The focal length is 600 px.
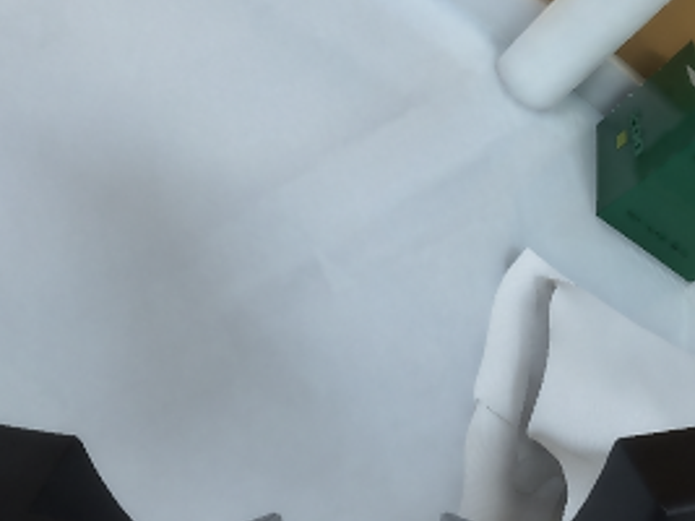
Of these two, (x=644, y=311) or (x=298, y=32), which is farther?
(x=644, y=311)

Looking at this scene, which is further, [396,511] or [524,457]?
[524,457]

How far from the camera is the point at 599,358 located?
32.0 cm

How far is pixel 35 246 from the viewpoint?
0.739 ft

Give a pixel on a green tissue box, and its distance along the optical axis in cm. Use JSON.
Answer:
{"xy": [688, 196], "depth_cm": 36.9}

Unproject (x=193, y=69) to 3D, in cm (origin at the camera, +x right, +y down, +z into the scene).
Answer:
(-8.4, -10.2, 30.5)

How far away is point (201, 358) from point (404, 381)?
3.77 inches

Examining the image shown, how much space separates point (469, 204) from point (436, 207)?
2.7 cm

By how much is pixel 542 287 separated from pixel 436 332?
0.087 meters

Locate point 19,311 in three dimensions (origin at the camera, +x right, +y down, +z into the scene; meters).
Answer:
(-0.129, 0.022, 0.211)

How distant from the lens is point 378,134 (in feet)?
1.135

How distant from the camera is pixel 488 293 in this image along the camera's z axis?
327 millimetres

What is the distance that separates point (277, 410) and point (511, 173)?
0.766 feet

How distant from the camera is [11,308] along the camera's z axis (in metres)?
0.210

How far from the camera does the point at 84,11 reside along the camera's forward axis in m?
0.288

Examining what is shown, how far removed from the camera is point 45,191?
237 mm

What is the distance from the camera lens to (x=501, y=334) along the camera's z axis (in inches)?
12.44

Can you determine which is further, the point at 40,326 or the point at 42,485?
the point at 40,326
